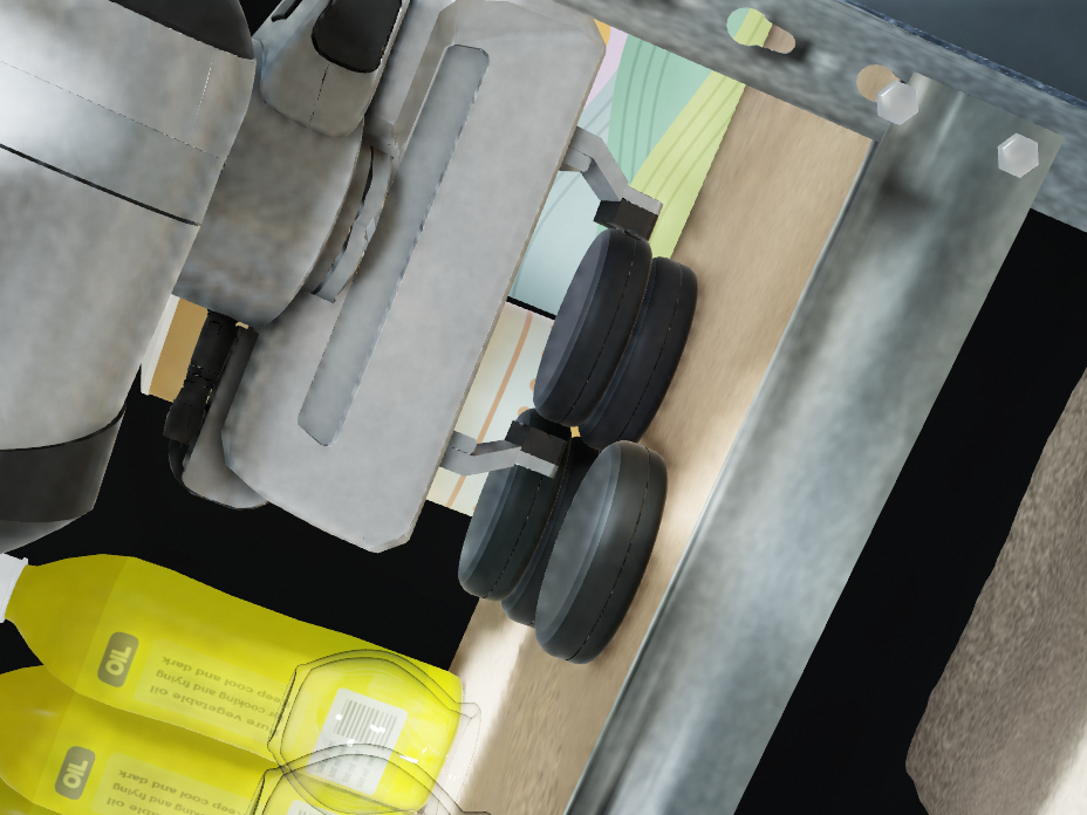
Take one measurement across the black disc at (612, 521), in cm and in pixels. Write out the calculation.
Physical span ≈ 7.7 cm
Endpoints: (561, 659), (641, 446)
Span in pixels = √((641 - 561)² + (659 - 446)²) = 228 px
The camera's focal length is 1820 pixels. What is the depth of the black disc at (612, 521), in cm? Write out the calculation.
Distance = focal length × physical span / span in pixels = 1820 × 7.7 / 228 = 61.5 cm
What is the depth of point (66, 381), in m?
0.474
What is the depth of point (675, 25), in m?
0.504
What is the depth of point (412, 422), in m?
0.624
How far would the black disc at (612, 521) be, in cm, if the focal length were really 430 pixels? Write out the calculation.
Distance = focal length × physical span / span in pixels = 430 × 7.7 / 228 = 14.5 cm
